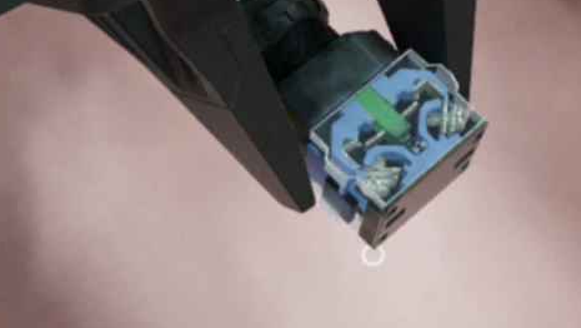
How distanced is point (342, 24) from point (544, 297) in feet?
0.356

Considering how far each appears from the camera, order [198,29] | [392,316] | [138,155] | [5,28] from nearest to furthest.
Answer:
[198,29], [392,316], [138,155], [5,28]

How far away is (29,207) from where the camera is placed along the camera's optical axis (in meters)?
0.363

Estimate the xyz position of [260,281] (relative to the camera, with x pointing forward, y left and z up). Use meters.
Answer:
(0.344, 0.009, -0.034)

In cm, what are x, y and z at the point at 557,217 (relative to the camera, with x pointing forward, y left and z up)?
(34.5, -7.8, -1.5)

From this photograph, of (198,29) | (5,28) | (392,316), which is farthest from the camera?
(5,28)

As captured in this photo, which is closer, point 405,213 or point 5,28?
point 405,213

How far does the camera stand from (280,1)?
26.8 centimetres

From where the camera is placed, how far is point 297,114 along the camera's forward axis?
25.6 cm

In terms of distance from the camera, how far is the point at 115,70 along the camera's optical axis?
38.0 cm

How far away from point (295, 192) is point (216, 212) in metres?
0.107

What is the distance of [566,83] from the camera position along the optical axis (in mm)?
365

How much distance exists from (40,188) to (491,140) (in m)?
0.139

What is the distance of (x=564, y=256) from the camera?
1.115 ft

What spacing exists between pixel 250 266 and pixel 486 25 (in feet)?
0.356

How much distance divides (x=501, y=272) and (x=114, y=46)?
0.144m

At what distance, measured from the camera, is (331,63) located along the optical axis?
0.857 feet

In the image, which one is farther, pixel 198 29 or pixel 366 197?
pixel 366 197

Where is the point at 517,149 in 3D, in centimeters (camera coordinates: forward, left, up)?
(35.6, -6.8, 0.4)

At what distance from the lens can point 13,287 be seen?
0.352m

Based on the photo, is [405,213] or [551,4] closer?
[405,213]

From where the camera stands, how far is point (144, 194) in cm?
36.0
